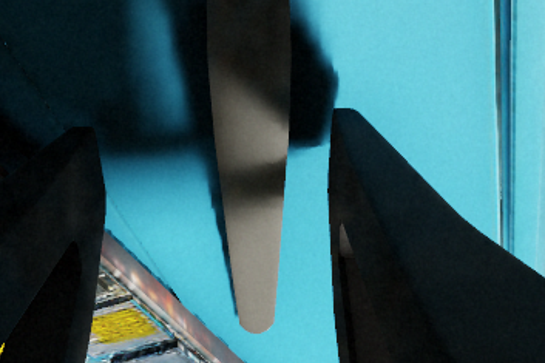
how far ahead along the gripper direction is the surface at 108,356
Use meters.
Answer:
0.007 m.
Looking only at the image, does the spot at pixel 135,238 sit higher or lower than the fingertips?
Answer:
Lower.
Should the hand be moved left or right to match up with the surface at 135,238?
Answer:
Left.
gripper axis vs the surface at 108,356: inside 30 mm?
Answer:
No.
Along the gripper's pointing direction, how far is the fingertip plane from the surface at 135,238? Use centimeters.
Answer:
0.9 cm.
